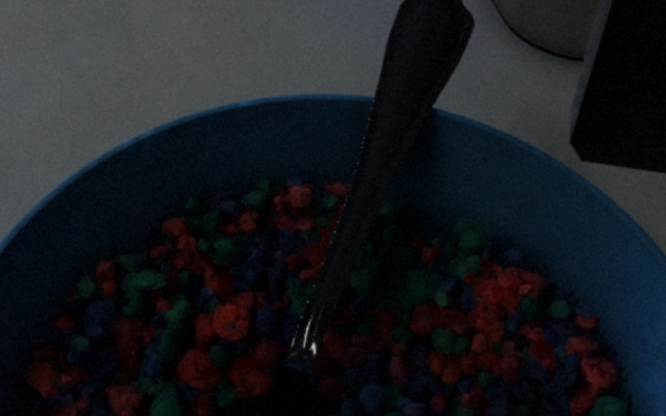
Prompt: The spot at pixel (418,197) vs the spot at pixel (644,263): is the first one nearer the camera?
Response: No.

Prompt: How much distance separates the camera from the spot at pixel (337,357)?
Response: It's roughly 22.9 cm from the lens.

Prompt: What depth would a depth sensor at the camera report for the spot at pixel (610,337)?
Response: 21.6 cm from the camera.

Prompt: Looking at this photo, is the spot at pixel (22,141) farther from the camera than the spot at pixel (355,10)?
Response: No.

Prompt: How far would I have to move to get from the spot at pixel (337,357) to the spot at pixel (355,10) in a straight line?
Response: ~19.3 cm

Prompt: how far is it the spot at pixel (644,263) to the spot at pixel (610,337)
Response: Looks like 2.2 cm.

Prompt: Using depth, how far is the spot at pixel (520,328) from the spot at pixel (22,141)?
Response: Just about 20.4 cm.

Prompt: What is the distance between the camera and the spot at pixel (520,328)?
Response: Roughly 22.6 cm.

